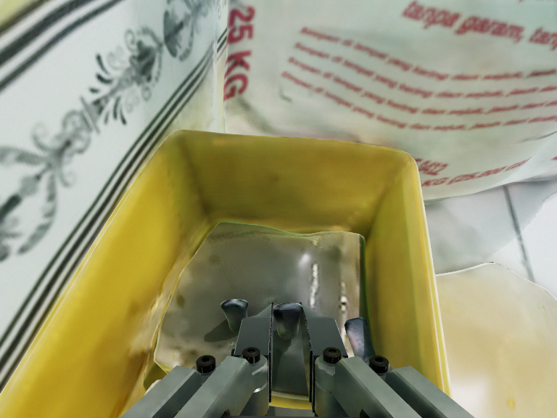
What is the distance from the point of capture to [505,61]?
172 millimetres

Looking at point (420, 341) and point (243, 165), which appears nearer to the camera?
point (420, 341)

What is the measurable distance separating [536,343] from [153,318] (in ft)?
0.786

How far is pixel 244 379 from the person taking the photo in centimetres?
9.1

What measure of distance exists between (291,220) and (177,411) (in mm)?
181

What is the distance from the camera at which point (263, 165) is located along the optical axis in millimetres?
229

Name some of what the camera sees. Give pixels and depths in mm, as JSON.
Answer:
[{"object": "small dark cylinder", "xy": [283, 319], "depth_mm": 158}]

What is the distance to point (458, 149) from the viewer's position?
0.215 m

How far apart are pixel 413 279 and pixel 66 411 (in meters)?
0.160

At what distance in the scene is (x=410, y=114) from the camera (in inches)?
7.94

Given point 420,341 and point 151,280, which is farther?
point 151,280

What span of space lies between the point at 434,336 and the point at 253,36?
189 millimetres

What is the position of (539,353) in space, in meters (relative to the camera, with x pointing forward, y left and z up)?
(0.215, -0.162, -0.090)

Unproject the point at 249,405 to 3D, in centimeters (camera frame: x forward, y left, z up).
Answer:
(10.0, 0.8, -5.7)

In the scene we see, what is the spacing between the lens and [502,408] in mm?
187

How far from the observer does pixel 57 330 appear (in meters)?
0.143

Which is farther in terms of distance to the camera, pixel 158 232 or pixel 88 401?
pixel 158 232

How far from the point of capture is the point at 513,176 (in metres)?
0.293
